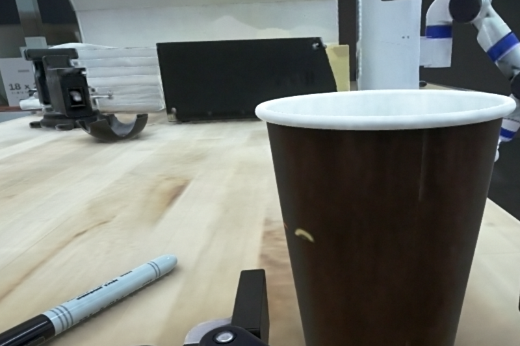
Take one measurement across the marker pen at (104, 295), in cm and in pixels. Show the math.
Physical size ≈ 8.1 cm
Opposite edges: (52, 322), (177, 260)
Size in pixels = sqrt((177 - 52)^2 + (322 - 260)^2) = 140 px
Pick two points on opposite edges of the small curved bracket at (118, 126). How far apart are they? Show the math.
Physical size ≈ 10.0 cm
Opposite edges: (81, 128), (144, 126)
Size in pixels = sqrt((144 - 81)^2 + (128 - 126)^2) = 63 px
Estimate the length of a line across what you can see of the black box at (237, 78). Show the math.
Physical size ≈ 32.7 cm
Opposite edges: (161, 83), (332, 72)
Size in pixels = sqrt((332 - 161)^2 + (83 - 72)^2) = 171 px
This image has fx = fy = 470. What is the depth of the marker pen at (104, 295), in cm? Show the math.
Depth = focal length * physical size / size in pixels = 470 * 8.1 / 140 = 27.2 cm
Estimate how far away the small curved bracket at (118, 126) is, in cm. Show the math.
Depth = focal length * physical size / size in pixels = 470 * 10.0 / 63 = 74.6 cm
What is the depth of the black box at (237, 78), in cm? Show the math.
Depth = focal length * physical size / size in pixels = 470 * 32.7 / 171 = 89.9 cm
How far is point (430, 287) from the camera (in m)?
0.155
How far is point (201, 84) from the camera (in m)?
0.894
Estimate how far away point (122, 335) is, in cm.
22.5
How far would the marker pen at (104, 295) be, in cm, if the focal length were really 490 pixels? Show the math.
Depth = focal length * physical size / size in pixels = 490 * 8.1 / 140 = 28.4 cm
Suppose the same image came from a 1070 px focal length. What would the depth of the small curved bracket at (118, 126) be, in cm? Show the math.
Depth = focal length * physical size / size in pixels = 1070 * 10.0 / 63 = 169.8 cm
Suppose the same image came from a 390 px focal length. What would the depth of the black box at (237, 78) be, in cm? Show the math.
Depth = focal length * physical size / size in pixels = 390 * 32.7 / 171 = 74.6 cm
